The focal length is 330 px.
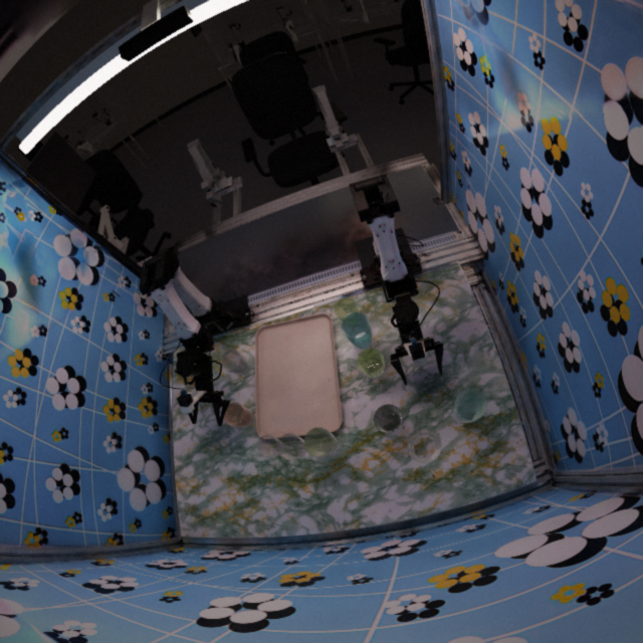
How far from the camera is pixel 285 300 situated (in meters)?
1.150

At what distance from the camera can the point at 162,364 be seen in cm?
121.0

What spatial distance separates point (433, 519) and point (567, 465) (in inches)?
15.12

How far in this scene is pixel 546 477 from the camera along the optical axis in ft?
2.238

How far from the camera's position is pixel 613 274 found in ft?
1.210

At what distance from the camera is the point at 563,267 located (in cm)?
52.3

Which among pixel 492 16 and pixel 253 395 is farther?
pixel 253 395

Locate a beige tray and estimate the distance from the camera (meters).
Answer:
(282, 383), 1.017 meters

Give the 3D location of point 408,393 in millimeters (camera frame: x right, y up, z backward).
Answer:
(242, -200, -892)

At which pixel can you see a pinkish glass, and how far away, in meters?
(234, 417), 0.989 meters

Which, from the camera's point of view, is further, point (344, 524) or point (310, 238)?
point (310, 238)

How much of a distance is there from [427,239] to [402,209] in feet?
0.573

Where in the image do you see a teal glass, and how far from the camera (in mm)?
[355,326], 978 mm

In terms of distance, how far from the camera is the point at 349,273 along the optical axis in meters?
1.117

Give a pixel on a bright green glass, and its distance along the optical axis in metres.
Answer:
(376, 363), 0.949 metres

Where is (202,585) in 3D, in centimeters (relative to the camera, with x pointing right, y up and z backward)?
(-23.9, -52.9, -49.0)

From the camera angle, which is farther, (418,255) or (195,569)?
(418,255)

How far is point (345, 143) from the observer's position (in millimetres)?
1414

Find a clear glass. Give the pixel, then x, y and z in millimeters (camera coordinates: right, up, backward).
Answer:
(228, 362), at (-306, -134, -1062)

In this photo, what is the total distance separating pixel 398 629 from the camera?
0.822ft

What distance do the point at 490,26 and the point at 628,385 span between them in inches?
26.87

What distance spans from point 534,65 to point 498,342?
2.421 ft
